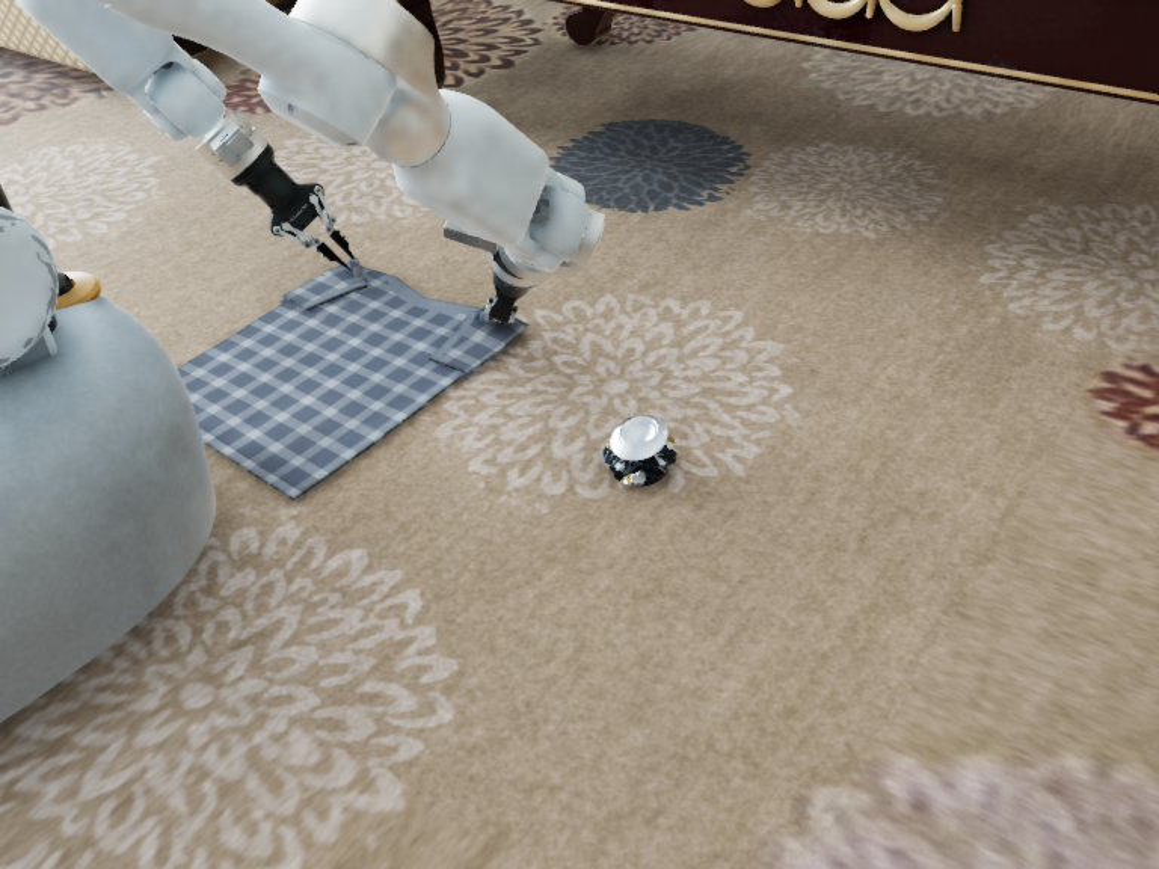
Q1. Does the small crumpled container at (640, 454) stretch wider than 0.03 meters?
A) No
B) Yes
A1. B

Q2. Estimate how far from the lens the small crumpled container at (640, 454) is.
A) 1.692 meters
B) 1.193 meters
C) 2.400 meters
D) 0.841 meters
A2. B

